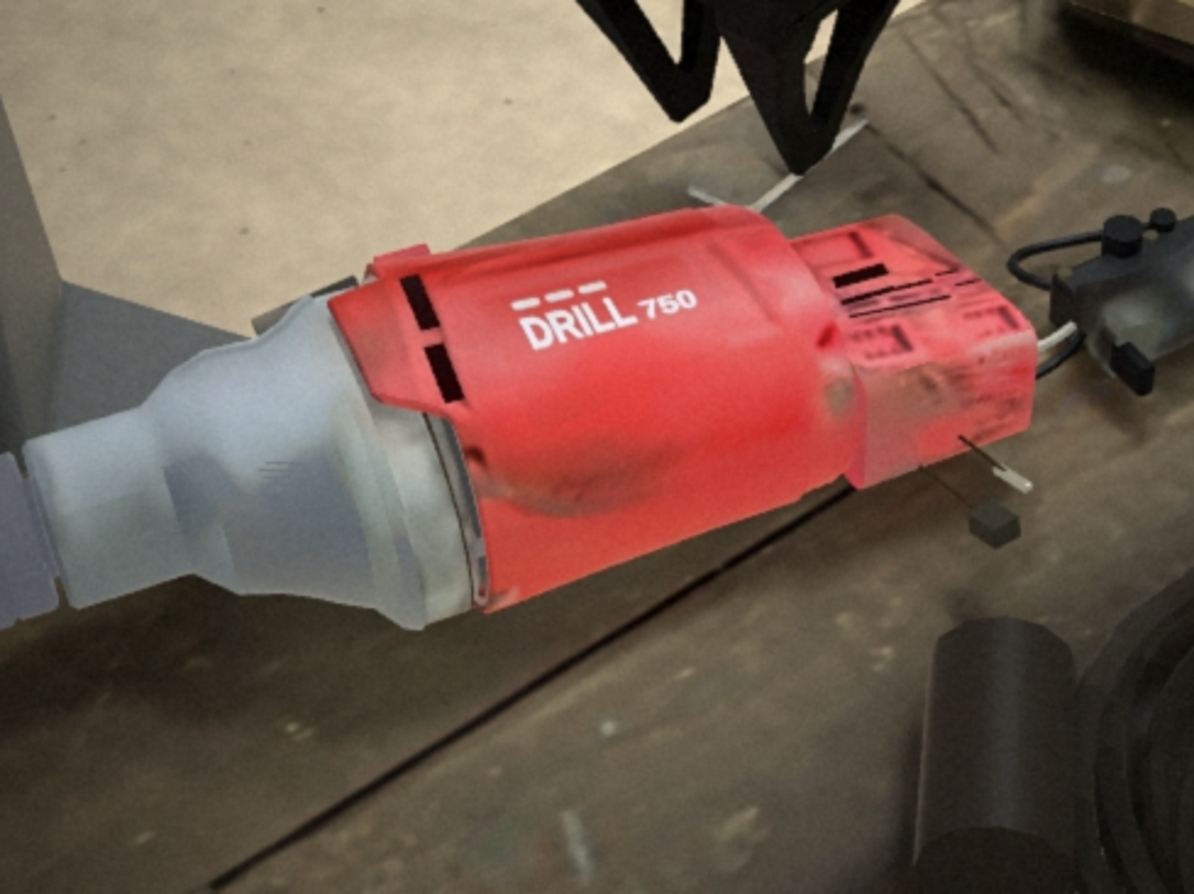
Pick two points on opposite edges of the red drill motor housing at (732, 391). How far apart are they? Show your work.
True size ≈ 14.0 cm
Endpoints: (452, 427), (1037, 353)
Size in the image = sqrt((1037 - 452)^2 + (427 - 353)^2) = 590 px
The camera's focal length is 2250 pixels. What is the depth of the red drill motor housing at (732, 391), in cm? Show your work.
Depth = focal length * true size / size in the image = 2250 * 14.0 / 590 = 53.4 cm
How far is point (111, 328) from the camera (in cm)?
116.9
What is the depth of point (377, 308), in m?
0.512
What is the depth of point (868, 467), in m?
0.533
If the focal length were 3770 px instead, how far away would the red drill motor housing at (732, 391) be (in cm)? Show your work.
Depth = focal length * true size / size in the image = 3770 * 14.0 / 590 = 89.5 cm
